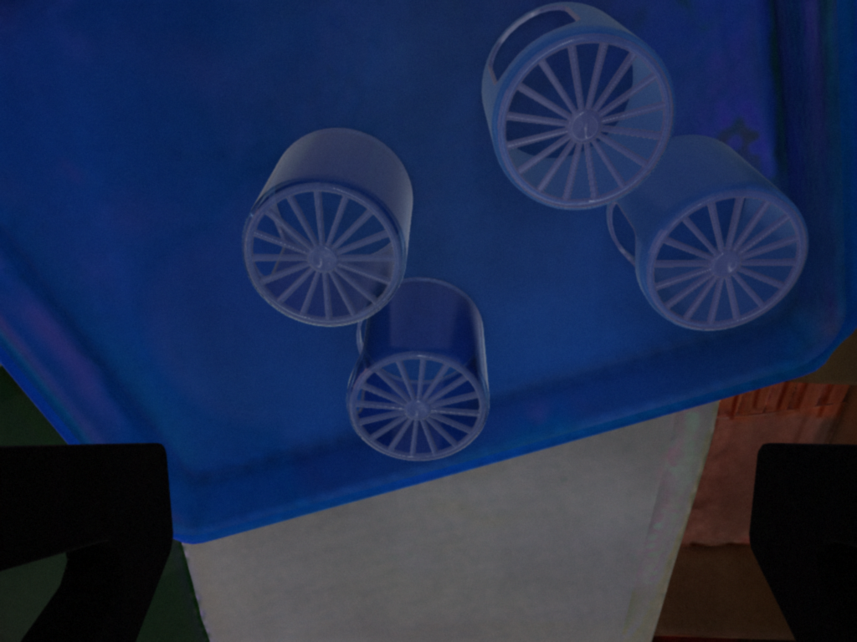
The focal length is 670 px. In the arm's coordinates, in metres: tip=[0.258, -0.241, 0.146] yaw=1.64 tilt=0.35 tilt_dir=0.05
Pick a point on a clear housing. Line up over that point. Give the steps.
Clear housing: at (410, 317)
Spot straight below the gripper: (444, 113)
Gap right in the image ≈ -0.013 m
Gap up in the image ≈ -0.069 m
Image right, in the arm's axes = (cos(yaw), sin(yaw)) = (cos(1.64), sin(1.64)) = (-0.069, 0.998)
Image up, in the arm's axes = (-sin(yaw), cos(yaw)) = (-0.998, -0.069)
Move = gap right · image right + gap up · image up = -0.013 · (-0.069, 0.998) + (-0.069) · (-0.998, -0.069) = (0.070, -0.008) m
Goal = tip + move = (0.258, -0.241) + (0.070, -0.008) = (0.328, -0.249) m
Length of the move = √(0.070² + (-0.008)²) = 0.070 m
Lined up to begin with (within 0.02 m)? 0.070 ≥ 0.02, so no
